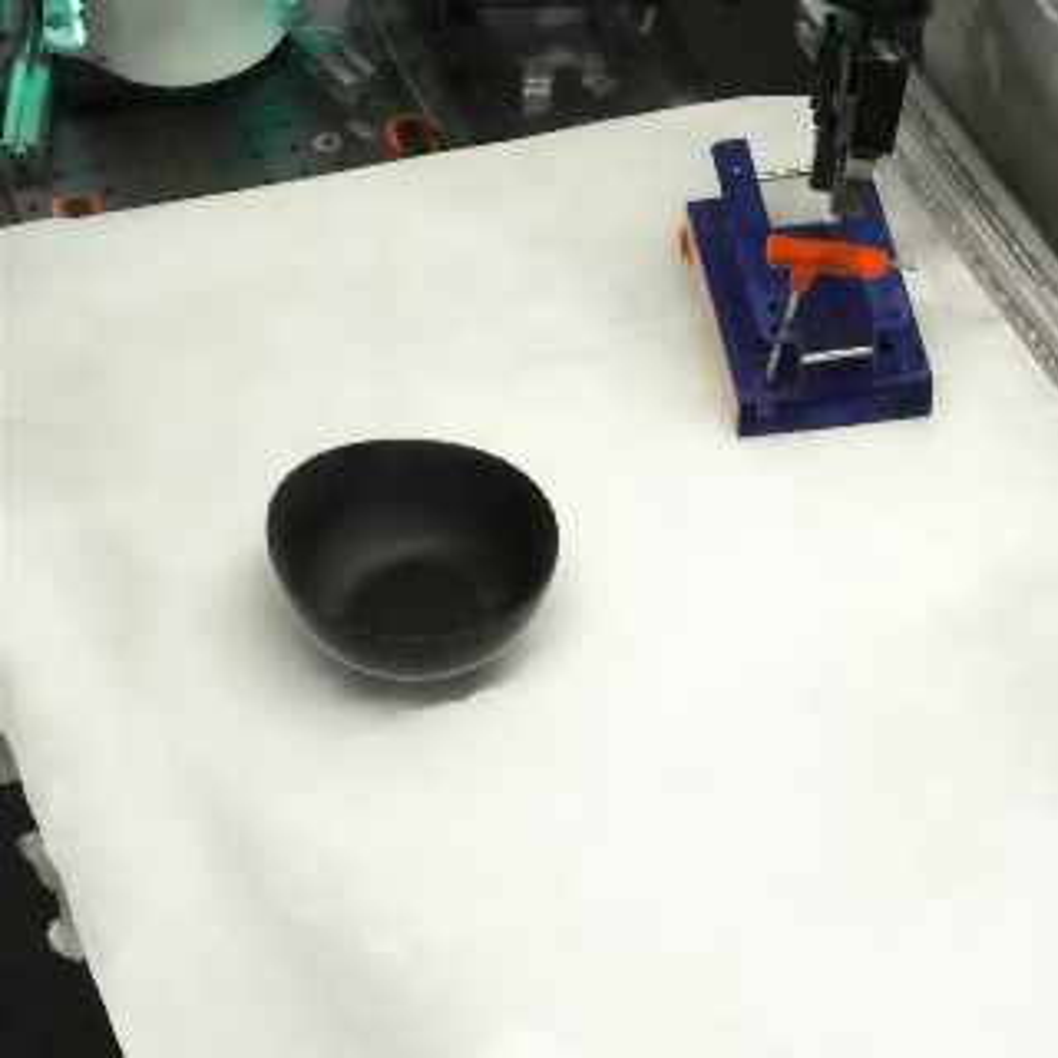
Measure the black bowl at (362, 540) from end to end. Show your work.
True size ≈ 16.8 cm
Edges: (271, 560), (558, 560)
Size in pixels = 558 - 271 = 287 px
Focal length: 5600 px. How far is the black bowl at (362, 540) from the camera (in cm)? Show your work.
Depth = focal length × true size / size in pixels = 5600 × 16.8 / 287 = 327.8 cm
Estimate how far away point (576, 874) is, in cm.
318.6
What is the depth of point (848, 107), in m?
3.300
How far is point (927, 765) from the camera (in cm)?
325.3
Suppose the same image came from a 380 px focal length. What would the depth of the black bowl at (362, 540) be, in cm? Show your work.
Depth = focal length × true size / size in pixels = 380 × 16.8 / 287 = 22.2 cm
